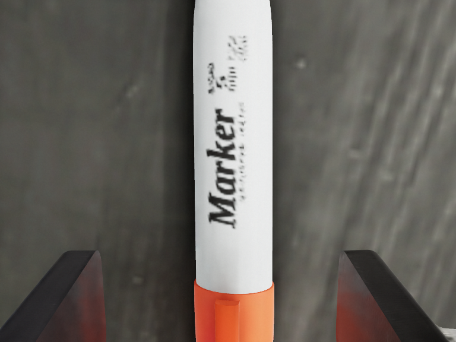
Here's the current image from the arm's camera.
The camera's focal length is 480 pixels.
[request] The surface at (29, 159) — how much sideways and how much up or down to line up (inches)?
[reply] 2 in to the left / 1 in up.
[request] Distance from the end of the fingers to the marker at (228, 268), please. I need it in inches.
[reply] About 1 in.
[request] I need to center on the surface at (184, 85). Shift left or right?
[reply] Left.
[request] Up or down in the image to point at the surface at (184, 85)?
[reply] Up.
